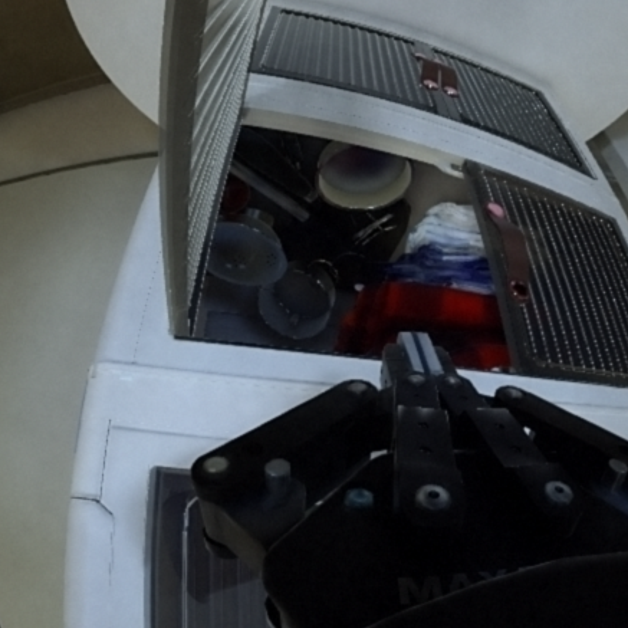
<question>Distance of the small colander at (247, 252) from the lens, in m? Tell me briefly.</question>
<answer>In this image, the depth of the small colander at (247, 252) is roughly 0.464 m.</answer>
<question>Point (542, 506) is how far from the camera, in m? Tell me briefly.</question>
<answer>The camera sees point (542, 506) at a depth of 0.064 m.</answer>
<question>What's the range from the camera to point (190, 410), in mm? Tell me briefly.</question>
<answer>The z-distance from the camera to point (190, 410) is 180 mm.</answer>
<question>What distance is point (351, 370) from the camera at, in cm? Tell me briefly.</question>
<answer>The range from the camera to point (351, 370) is 20.7 cm.</answer>
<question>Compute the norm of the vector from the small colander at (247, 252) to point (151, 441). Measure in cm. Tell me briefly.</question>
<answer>From the small colander at (247, 252) to point (151, 441) it is 32.0 cm.</answer>
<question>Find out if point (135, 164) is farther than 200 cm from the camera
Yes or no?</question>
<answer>no</answer>
